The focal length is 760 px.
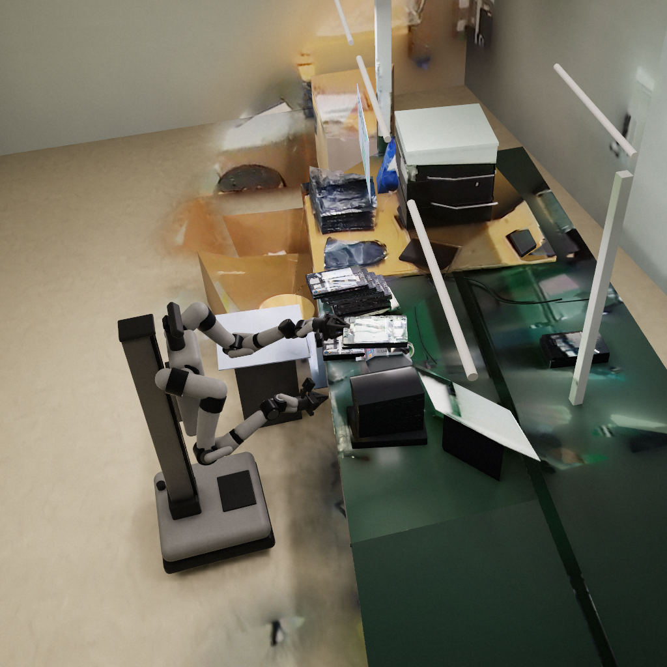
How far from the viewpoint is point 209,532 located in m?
3.243

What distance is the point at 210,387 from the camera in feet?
8.860

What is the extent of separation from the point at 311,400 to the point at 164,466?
0.707 metres

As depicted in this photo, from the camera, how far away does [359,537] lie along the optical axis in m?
2.558

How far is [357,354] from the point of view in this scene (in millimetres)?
3222

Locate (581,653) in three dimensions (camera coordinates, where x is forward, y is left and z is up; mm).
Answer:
(2215, -727, -937)

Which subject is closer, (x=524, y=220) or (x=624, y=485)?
(x=624, y=485)

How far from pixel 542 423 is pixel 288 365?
4.379 feet

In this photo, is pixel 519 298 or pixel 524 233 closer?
pixel 519 298

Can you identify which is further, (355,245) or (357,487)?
(355,245)

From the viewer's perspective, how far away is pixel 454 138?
3702 millimetres

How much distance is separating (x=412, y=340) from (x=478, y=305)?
1.279 ft

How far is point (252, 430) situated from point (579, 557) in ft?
4.024

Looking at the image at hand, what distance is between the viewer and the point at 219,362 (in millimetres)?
3456

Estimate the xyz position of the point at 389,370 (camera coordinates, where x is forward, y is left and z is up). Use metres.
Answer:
(2.841, -0.209, -0.141)

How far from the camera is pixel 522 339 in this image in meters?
3.272

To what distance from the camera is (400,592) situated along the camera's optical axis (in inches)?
94.33
